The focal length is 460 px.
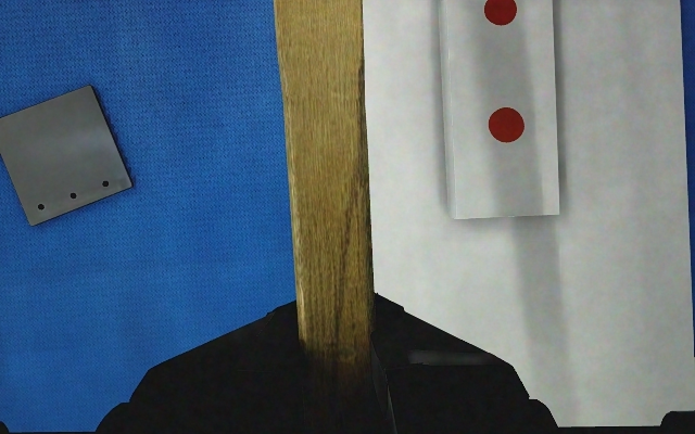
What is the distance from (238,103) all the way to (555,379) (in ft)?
0.805

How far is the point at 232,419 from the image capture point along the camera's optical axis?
0.256ft

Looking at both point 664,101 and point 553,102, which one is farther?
point 664,101

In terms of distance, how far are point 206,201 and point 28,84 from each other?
12.0 cm

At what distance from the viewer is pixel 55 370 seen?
26.9 centimetres

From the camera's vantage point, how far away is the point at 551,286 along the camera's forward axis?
0.265 metres

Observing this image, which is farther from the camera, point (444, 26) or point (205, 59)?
point (205, 59)

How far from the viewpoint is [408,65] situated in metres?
0.256

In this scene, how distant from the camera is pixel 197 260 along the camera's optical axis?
270mm

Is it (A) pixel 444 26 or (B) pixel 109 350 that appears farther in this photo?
(B) pixel 109 350

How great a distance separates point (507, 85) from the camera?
0.794 feet

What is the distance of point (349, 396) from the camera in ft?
0.353

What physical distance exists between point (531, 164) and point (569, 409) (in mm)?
147

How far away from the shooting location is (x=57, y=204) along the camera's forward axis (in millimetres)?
263

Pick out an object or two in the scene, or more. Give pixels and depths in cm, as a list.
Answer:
- wooden hammer (324, 89): 11.2 cm
- thin plate (72, 156): 26.2 cm

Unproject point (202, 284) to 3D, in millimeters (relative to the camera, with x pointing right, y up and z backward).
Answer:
(-86, -40, -271)

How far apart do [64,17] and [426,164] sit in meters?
0.222

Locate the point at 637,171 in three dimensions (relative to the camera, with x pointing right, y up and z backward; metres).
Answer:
(0.168, 0.026, -0.265)
